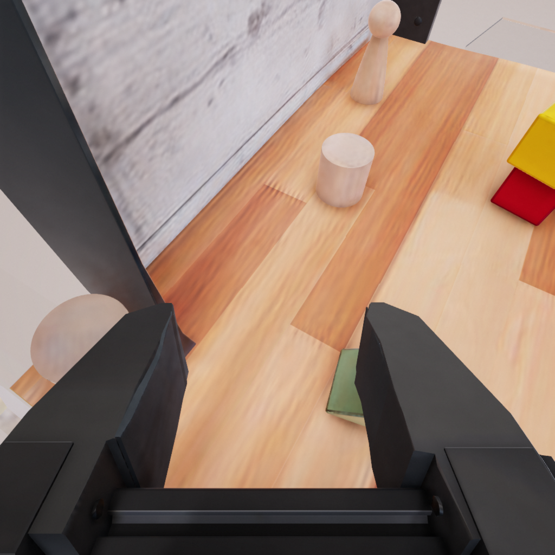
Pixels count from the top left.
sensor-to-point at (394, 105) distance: 269 mm
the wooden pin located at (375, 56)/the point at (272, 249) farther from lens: the wooden pin located at (375, 56)
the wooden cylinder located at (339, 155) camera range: 193 mm
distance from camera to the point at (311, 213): 211 mm
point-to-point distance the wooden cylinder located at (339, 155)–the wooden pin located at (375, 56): 103 mm
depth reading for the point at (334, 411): 148 mm
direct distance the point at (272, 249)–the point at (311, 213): 34 mm
